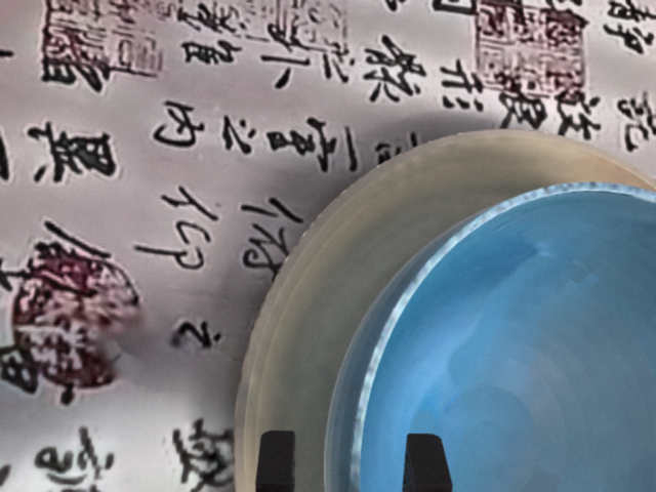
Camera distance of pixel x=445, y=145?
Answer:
24.8 centimeters
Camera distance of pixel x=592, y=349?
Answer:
26.3 centimeters
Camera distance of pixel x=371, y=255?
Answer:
25.7 centimeters
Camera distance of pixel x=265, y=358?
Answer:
22.7 centimeters
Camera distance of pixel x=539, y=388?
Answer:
26.6 centimeters
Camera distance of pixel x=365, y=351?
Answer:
18.3 centimeters
